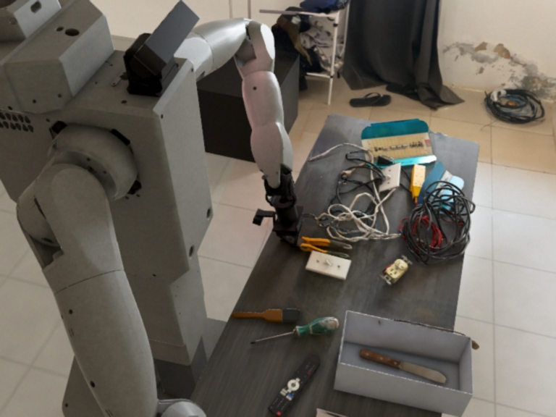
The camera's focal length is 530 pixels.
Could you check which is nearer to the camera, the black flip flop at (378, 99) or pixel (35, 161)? pixel (35, 161)
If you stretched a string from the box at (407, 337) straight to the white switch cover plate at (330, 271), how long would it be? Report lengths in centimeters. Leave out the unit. 29
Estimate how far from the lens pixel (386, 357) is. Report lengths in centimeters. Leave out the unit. 129
